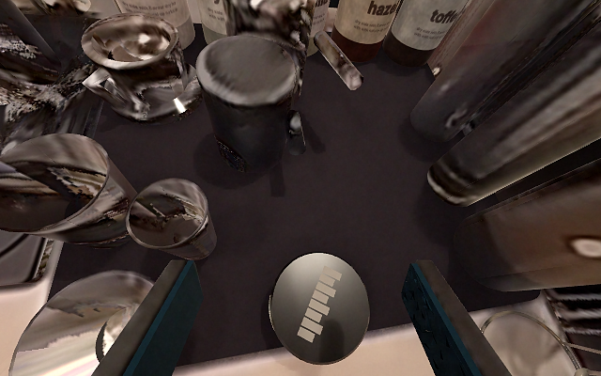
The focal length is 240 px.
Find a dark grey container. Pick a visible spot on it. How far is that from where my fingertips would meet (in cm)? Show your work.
Where the fingertips would meet: at (301, 280), depth ~ 9.3 cm
Dark grey container: at (235, 86), depth ~ 15.2 cm
Forward = object depth - fingertip depth = 15.2 - 9.3 = 5.9 cm
Right of the fingertips ~ -4.1 cm
Down from the fingertips ~ -9.8 cm
Straight-line distance = sqrt(forward**2 + right**2 + down**2) = sqrt(5.9**2 + (-4.1)**2 + (-9.8)**2) = 12.2 cm
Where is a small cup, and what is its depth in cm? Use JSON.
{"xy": [168, 224], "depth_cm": 16.7}
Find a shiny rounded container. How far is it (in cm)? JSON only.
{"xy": [121, 55], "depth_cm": 21.8}
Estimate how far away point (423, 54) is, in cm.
31.3
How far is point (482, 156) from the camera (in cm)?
19.1
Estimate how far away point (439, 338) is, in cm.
7.0
